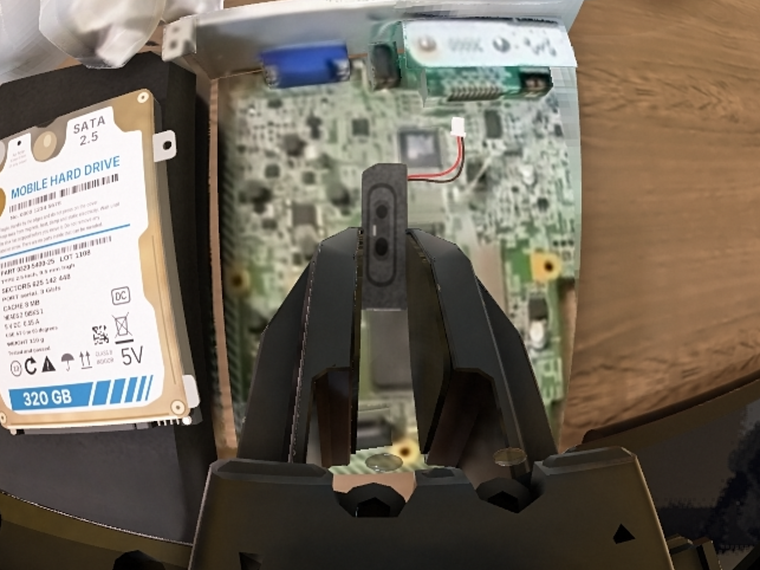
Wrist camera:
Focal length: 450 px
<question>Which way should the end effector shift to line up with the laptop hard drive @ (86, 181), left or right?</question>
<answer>left</answer>
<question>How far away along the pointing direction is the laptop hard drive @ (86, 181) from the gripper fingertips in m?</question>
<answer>0.013</answer>
